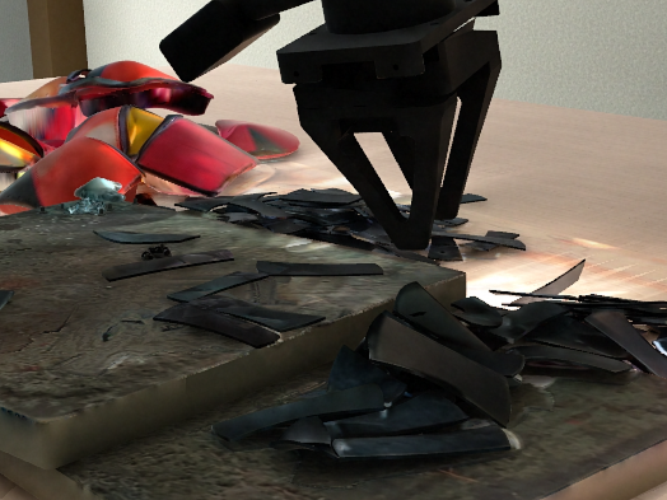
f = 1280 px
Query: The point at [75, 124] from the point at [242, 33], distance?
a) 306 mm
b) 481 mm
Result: b)
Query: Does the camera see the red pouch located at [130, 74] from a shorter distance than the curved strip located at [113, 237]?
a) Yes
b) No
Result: b)
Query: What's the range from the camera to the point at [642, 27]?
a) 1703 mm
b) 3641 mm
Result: a)
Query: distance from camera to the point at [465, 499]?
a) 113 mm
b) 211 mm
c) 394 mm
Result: c)
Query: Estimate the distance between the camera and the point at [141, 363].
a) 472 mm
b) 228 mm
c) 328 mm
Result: a)
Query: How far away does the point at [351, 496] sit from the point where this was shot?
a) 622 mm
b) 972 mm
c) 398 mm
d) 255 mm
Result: c)
